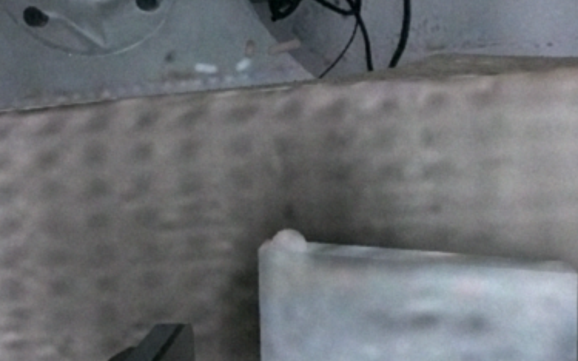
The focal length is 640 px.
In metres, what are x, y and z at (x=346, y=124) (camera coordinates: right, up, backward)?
(0.013, 0.013, -0.147)

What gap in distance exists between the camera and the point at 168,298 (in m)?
0.159

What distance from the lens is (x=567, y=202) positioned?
140 millimetres

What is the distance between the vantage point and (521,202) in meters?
0.142

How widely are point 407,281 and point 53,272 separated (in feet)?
0.279

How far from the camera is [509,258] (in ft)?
0.470

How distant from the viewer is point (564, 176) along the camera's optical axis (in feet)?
0.456

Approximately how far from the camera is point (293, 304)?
0.476ft

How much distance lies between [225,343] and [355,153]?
0.055 m

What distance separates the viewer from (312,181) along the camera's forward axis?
14.9cm

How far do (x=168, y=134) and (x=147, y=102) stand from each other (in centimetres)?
1.3

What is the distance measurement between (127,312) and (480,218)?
0.285 feet

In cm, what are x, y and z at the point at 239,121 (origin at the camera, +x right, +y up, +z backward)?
(-1.1, 1.4, -15.2)

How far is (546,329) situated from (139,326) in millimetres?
95

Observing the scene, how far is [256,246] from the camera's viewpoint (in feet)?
0.505

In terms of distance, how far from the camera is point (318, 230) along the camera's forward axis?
0.495 feet

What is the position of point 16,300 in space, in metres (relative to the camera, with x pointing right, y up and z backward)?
(-0.065, -0.028, -0.166)
